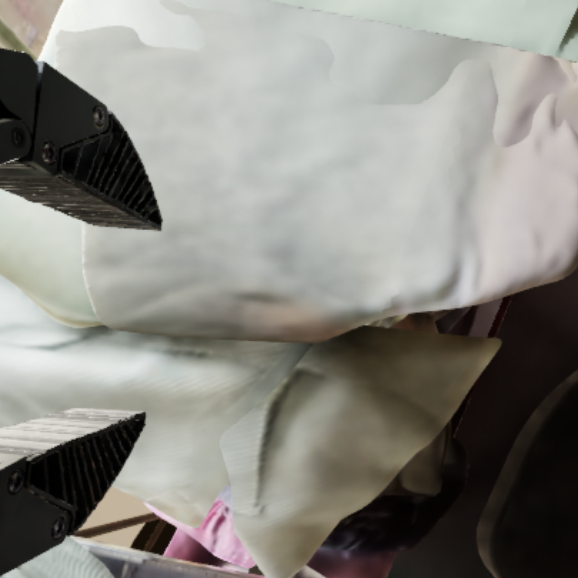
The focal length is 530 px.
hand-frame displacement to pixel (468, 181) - 13.0 centimetres right, then 6.1 centimetres up, then 5.4 centimetres forward
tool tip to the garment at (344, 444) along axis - 6.4 centimetres
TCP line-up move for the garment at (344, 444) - 7.4 centimetres right, then 5.6 centimetres down
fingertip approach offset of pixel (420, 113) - 6.3 centimetres
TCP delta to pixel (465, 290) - 12.6 centimetres right, then 1.2 centimetres up, then 4.3 centimetres forward
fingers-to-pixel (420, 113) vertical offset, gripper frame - 9.7 centimetres up
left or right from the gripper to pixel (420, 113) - right
